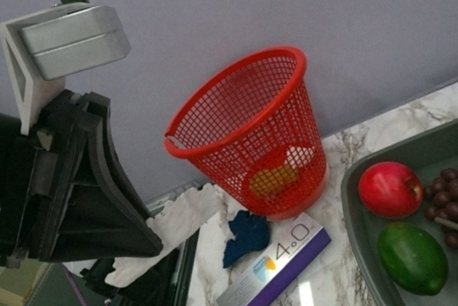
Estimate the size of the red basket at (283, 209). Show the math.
True span ≈ 27.7 cm
Edge pixels: (206, 81), (328, 168)
Apparent span = √((328 - 206)² + (168 - 81)²) = 150 px
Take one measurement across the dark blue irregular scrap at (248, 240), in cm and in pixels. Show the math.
True span ≈ 6.9 cm
Edge pixels: (230, 238), (268, 244)
Apparent span = √((268 - 230)² + (244 - 238)²) = 38 px
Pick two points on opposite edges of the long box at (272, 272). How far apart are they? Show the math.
True span ≈ 5.9 cm
Edge pixels: (257, 257), (286, 287)
Apparent span = √((286 - 257)² + (287 - 257)²) = 42 px
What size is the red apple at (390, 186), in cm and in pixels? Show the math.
True span ≈ 7.4 cm
Edge pixels: (390, 161), (390, 218)
Apparent span = 218 - 161 = 57 px
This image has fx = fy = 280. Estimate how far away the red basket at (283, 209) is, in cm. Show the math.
Depth = focal length · true span / apparent span = 280 · 27.7 / 150 = 51.7 cm
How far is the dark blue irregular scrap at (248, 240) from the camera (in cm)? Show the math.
Depth = focal length · true span / apparent span = 280 · 6.9 / 38 = 50.8 cm
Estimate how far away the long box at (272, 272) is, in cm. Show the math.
Depth = focal length · true span / apparent span = 280 · 5.9 / 42 = 39.3 cm
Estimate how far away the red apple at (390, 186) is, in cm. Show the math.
Depth = focal length · true span / apparent span = 280 · 7.4 / 57 = 36.4 cm
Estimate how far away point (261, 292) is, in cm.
39.3
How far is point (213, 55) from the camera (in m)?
0.539
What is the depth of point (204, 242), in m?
0.581
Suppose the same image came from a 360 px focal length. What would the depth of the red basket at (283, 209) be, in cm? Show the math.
Depth = focal length · true span / apparent span = 360 · 27.7 / 150 = 66.5 cm
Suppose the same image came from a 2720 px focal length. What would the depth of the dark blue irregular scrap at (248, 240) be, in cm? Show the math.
Depth = focal length · true span / apparent span = 2720 · 6.9 / 38 = 493.9 cm
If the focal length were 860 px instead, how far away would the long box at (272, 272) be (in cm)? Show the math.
Depth = focal length · true span / apparent span = 860 · 5.9 / 42 = 120.8 cm
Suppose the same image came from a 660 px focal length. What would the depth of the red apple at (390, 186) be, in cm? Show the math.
Depth = focal length · true span / apparent span = 660 · 7.4 / 57 = 85.7 cm
